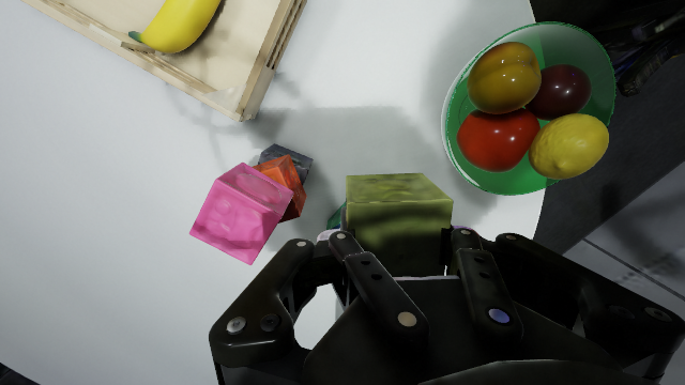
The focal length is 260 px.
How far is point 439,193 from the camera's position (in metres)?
0.141

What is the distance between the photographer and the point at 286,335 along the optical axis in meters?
0.074

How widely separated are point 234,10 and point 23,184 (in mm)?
380

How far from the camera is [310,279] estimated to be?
0.390 ft

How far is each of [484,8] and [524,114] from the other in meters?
0.129

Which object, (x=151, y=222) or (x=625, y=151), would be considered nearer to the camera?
(x=151, y=222)

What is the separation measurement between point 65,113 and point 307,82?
30.5 centimetres

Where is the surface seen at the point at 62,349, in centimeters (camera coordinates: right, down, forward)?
(-50.1, 28.1, 46.6)

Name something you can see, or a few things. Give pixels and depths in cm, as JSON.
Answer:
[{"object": "pink block", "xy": [257, 204], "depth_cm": 19.1}, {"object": "yellow banana", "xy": [184, 30], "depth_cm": 25.9}, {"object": "brownish yellow fruit", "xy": [510, 72], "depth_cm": 21.4}, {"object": "red fruit", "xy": [495, 134], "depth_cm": 25.5}, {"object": "yellow lemon", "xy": [566, 145], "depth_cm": 22.5}, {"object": "dark gray block", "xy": [305, 165], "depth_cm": 30.6}]

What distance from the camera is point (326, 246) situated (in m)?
0.127

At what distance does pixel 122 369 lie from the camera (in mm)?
483

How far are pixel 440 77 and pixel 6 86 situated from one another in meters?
0.518

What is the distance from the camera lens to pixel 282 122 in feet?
1.065

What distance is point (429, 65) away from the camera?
0.301m

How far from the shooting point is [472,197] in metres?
0.357

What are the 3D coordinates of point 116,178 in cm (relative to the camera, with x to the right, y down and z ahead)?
(-30.6, -2.0, 35.2)

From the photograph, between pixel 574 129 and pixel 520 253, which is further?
pixel 574 129

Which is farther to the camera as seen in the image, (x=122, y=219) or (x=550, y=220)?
(x=550, y=220)
